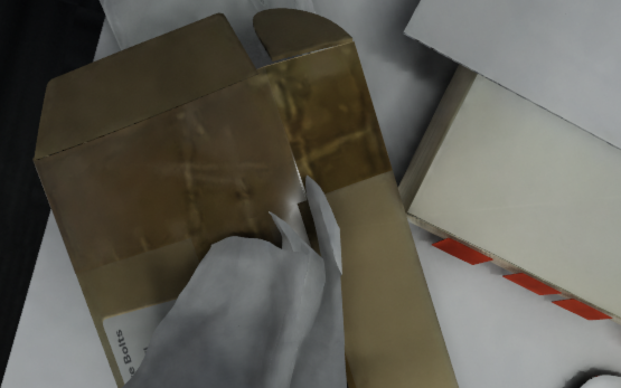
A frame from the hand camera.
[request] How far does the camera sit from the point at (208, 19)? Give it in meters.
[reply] It's 0.178 m away.
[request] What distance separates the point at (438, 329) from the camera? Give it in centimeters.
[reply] Roughly 18.6 cm from the viewpoint.
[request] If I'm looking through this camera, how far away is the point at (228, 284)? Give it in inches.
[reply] Roughly 6.1 in from the viewpoint.
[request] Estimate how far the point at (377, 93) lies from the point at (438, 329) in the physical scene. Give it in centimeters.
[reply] approx 13.3 cm
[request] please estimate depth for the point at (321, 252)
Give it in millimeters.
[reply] Somewhere near 165 mm.
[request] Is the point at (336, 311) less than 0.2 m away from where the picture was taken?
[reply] Yes
